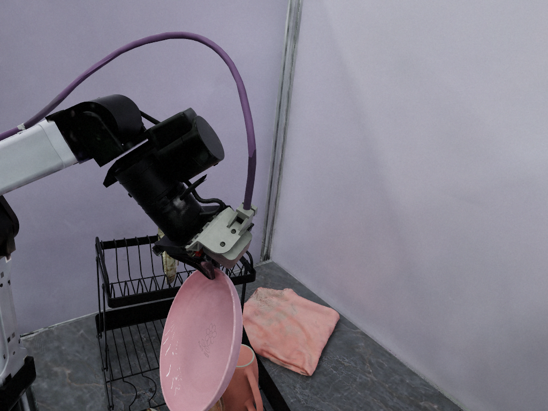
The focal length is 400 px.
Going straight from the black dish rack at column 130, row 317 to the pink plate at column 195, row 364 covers 40.0 centimeters.
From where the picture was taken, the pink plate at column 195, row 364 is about 57.3 centimeters away.
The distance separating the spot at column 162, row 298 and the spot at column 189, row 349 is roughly 11.9 centimeters.
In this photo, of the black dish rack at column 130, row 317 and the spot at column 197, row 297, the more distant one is the black dish rack at column 130, row 317.
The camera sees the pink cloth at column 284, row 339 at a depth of 93.3 centimeters.
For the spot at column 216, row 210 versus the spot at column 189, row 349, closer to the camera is the spot at column 216, row 210.
